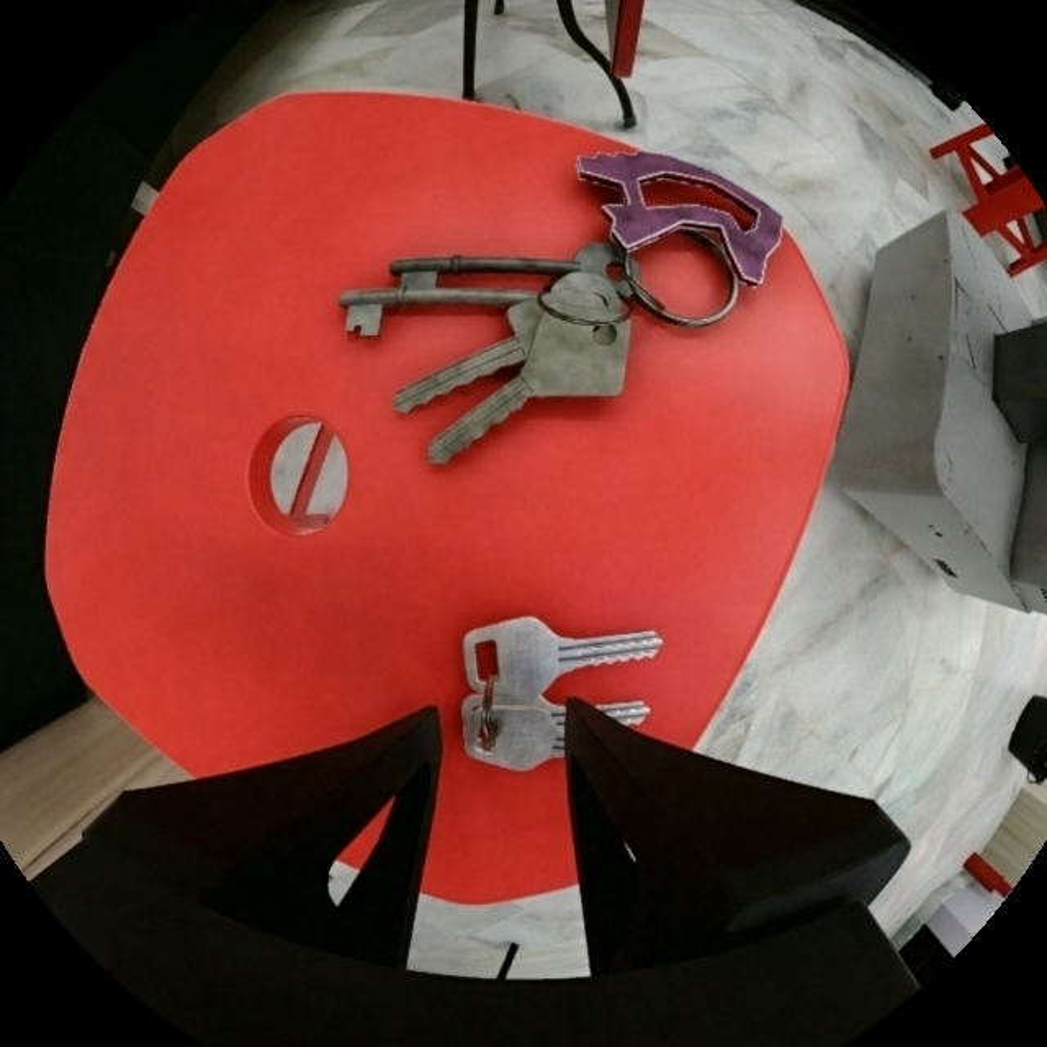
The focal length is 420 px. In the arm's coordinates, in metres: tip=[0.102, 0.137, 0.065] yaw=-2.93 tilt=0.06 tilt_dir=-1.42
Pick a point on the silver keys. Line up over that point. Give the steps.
Silver keys: at (511, 746)
Spot straight below the gripper: (503, 710)
Offset right in the picture ≈ 0.002 m
Offset up in the picture ≈ -0.013 m
Picture right, in the arm's axes = (cos(yaw), sin(yaw)) = (cos(-2.93), sin(-2.93)) = (-0.978, -0.210)
Picture up, in the arm's axes = (-sin(yaw), cos(yaw)) = (0.210, -0.978)
Move = offset right · picture right + offset up · picture up = 0.002 · (-0.978, -0.210) + (-0.013) · (0.210, -0.978) = (-0.005, 0.012) m
Target = tip + move = (0.102, 0.137) + (-0.005, 0.012) = (0.097, 0.149) m
Length of the move = √((-0.005)² + 0.012²) = 0.013 m
Already lined up (within 0.02 m)? 0.013 < 0.02, so yes
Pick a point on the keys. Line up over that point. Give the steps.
Keys: at (578, 350)
Spot straight below the gripper: (503, 710)
Offset right in the picture ≈ 0.018 m
Offset up in the picture ≈ 0.087 m
Picture right, in the arm's axes = (cos(yaw), sin(yaw)) = (cos(-2.93), sin(-2.93)) = (-0.978, -0.210)
Picture up, in the arm's axes = (-sin(yaw), cos(yaw)) = (0.210, -0.978)
Move = offset right · picture right + offset up · picture up = 0.018 · (-0.978, -0.210) + 0.087 · (0.210, -0.978) = (0.001, -0.089) m
Target = tip + move = (0.102, 0.137) + (0.001, -0.089) = (0.103, 0.048) m
Length of the move = √(0.001² + (-0.089)²) = 0.089 m
Already lined up (within 0.02 m)? 0.089 ≥ 0.02, so no
